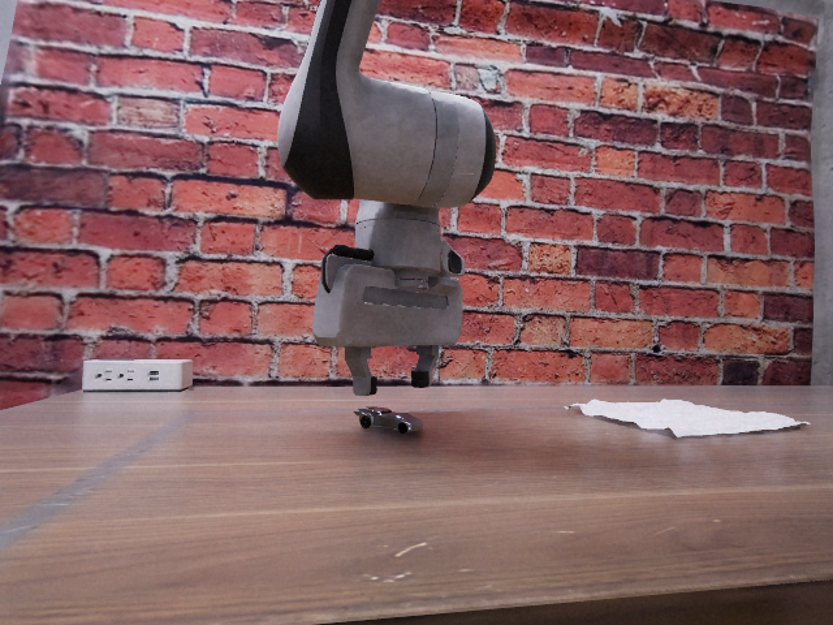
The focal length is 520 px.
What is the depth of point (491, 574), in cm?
21.8
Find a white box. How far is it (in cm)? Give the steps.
Pixel: (173, 374)
Opposite edges: (137, 359), (137, 391)
Size in the image = 391 − 359 = 32 px
Real size ≈ 4.9 cm
Distance = focal length × real size ÷ size in the image = 520 × 4.9 ÷ 32 = 79.6 cm
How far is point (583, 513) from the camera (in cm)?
29.4
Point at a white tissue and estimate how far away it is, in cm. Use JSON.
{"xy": [681, 423], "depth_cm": 56.7}
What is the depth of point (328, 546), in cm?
24.3
